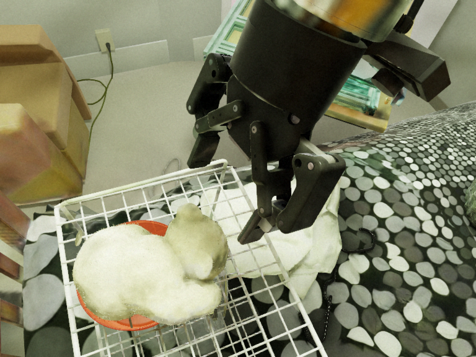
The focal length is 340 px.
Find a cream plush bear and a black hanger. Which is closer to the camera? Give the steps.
Cream plush bear: at (105, 268), depth ~ 30.3 cm
Black hanger: at (321, 336), depth ~ 70.1 cm
Depths: 30.3 < 70.1
Closer to the camera: cream plush bear
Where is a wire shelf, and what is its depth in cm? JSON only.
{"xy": [64, 271], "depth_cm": 38.9}
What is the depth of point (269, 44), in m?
0.19
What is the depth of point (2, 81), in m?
1.49
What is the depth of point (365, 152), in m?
0.99
